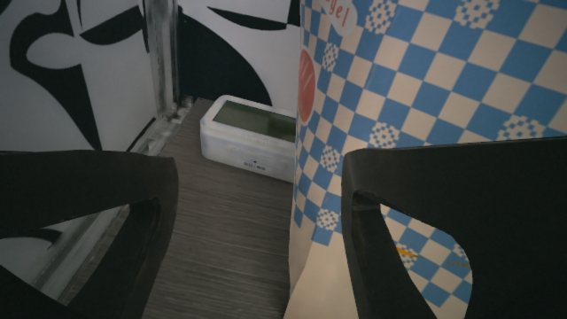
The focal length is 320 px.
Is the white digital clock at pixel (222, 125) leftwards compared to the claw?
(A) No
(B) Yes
(B)
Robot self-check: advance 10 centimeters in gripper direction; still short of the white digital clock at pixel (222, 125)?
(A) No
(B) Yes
(B)
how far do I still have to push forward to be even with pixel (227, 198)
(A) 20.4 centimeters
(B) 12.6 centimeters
(A)
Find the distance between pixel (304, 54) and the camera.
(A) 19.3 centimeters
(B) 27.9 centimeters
(A)
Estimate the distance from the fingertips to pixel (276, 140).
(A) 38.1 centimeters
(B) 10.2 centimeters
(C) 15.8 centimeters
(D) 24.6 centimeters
(D)
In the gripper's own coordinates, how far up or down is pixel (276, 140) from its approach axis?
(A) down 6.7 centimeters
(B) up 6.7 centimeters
(A)
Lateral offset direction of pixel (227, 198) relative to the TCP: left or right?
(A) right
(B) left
(B)
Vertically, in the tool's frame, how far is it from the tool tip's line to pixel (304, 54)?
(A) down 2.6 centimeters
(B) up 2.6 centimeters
(B)
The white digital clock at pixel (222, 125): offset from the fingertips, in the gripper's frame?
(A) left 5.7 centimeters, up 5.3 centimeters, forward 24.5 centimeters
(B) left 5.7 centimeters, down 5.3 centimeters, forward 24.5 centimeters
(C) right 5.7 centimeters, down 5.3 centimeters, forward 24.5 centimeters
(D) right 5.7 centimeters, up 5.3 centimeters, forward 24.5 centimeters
(B)
